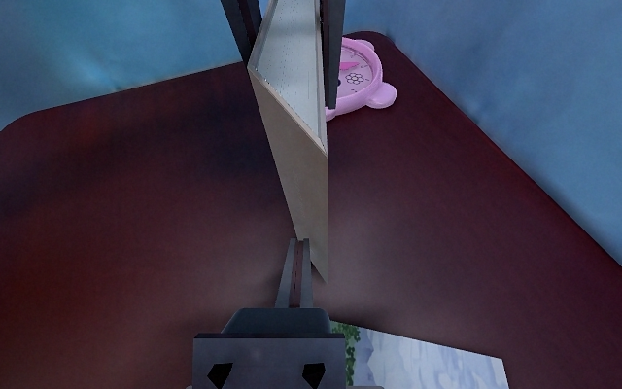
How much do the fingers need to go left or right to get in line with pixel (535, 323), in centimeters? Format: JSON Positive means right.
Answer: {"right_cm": 20.0}
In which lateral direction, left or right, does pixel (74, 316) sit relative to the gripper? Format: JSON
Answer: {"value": "left"}
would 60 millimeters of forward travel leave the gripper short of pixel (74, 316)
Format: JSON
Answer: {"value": false}
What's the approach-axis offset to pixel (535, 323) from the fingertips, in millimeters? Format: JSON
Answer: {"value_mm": 18}
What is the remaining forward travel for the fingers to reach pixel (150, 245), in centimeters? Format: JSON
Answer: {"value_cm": 7.8}
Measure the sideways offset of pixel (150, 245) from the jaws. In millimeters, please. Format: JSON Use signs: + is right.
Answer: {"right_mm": -158}
